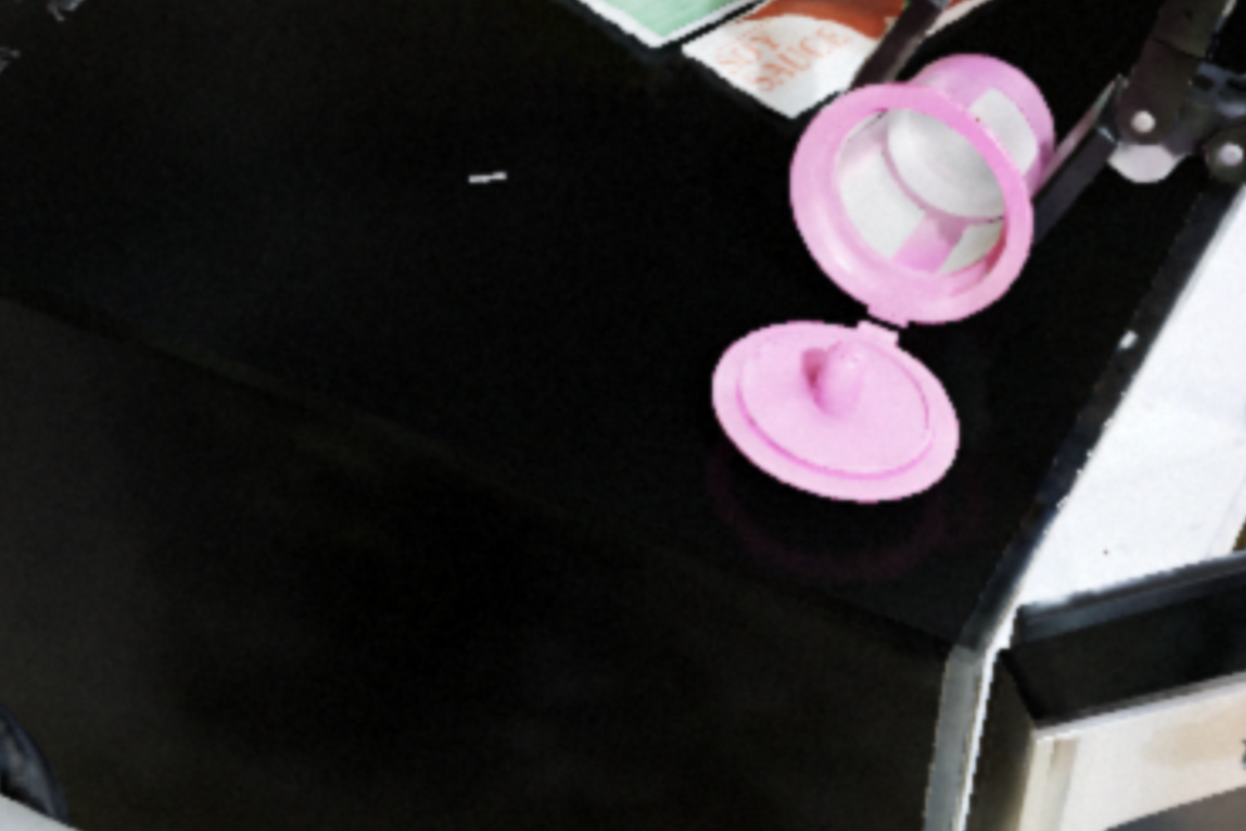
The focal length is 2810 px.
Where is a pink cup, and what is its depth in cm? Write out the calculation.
Location: (906, 187)
Opposite edges: (804, 241), (1053, 152)
Apparent size = √((1053 − 804)² + (241 − 152)²) = 264 px
Physical size ≈ 5.7 cm
Distance = focal length × physical size ÷ apparent size = 2810 × 5.7 ÷ 264 = 60.7 cm
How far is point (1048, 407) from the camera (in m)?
0.590
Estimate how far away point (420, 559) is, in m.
0.585
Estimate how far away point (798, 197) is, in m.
0.584
